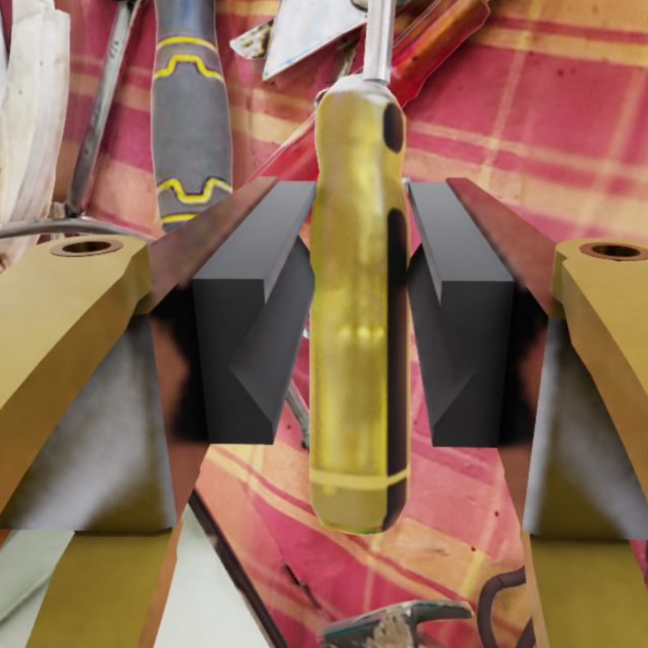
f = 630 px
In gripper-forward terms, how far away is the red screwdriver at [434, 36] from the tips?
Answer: About 4.3 in.
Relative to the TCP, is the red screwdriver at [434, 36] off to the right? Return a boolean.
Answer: True
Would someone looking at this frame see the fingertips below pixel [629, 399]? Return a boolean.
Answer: False.
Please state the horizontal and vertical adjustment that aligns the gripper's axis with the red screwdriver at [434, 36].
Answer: 0.9 in to the right and 1.7 in up.
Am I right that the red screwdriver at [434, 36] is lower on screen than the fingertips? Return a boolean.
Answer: False.
